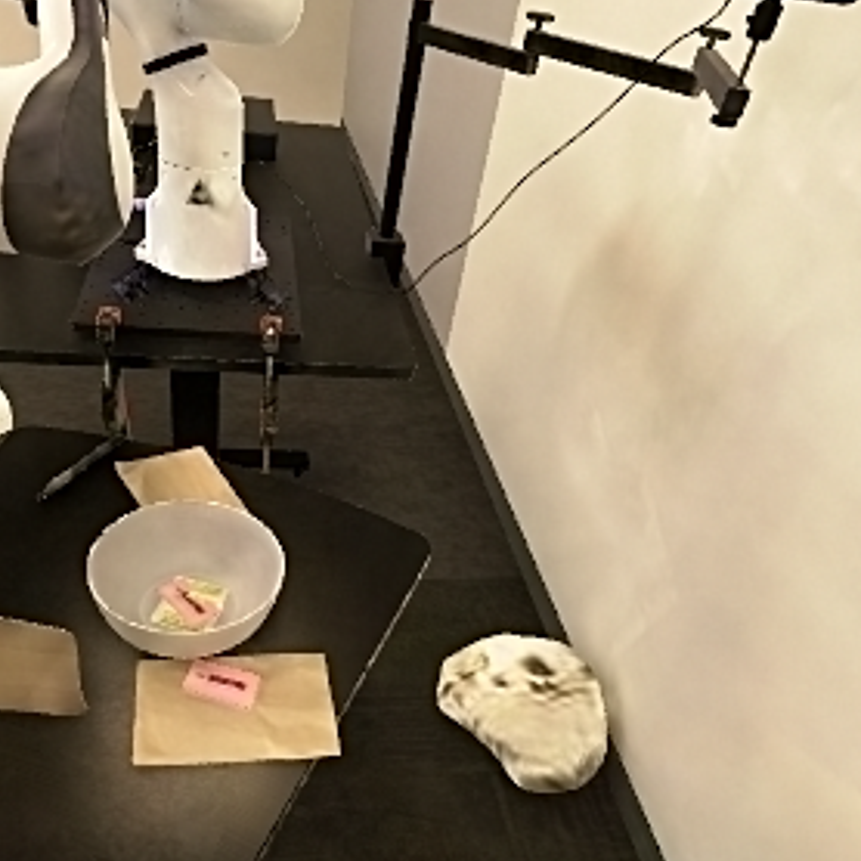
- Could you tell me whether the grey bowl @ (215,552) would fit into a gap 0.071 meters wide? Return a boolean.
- false
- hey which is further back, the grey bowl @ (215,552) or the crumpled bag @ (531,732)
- the crumpled bag
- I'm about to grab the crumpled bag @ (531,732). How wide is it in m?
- 0.38 meters
